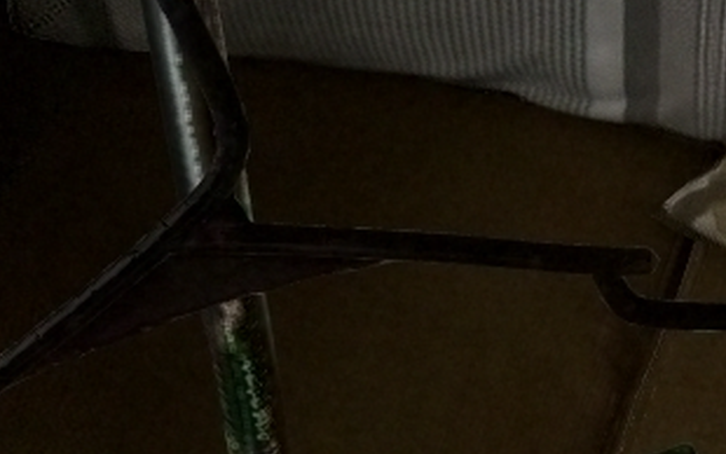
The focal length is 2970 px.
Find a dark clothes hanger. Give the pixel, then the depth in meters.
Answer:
(186,274), 0.661 meters

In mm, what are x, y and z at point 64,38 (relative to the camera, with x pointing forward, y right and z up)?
(2064, -204, 129)

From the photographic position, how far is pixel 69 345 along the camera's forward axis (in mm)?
671

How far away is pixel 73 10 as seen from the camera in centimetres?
204.8

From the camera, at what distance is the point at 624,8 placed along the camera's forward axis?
75.20 inches

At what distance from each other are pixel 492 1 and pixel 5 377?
1.28 meters

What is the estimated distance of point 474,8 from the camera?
6.366ft

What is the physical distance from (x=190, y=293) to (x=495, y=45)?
1305mm

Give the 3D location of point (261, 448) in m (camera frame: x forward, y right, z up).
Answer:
(1.204, -0.041, -0.089)

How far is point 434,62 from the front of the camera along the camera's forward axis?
6.512 ft

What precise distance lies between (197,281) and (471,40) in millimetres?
1309

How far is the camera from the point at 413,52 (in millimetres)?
1985

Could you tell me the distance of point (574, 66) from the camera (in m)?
1.94

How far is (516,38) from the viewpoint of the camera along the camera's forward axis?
194.6 centimetres
